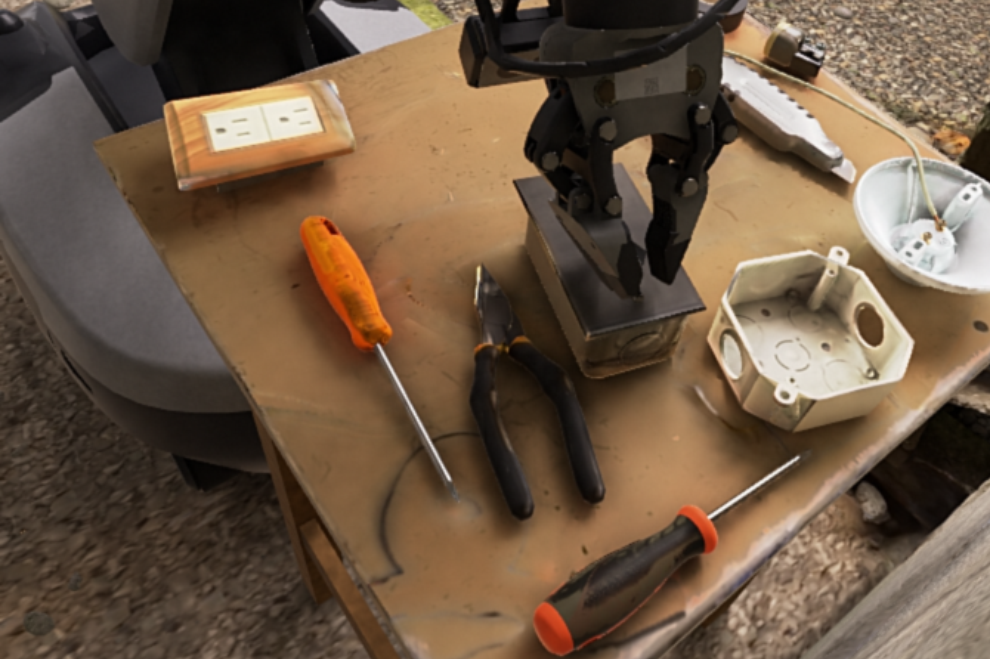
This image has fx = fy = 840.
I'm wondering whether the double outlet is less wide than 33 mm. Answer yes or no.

no

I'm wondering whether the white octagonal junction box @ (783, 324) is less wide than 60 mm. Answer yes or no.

no

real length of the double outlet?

99 mm

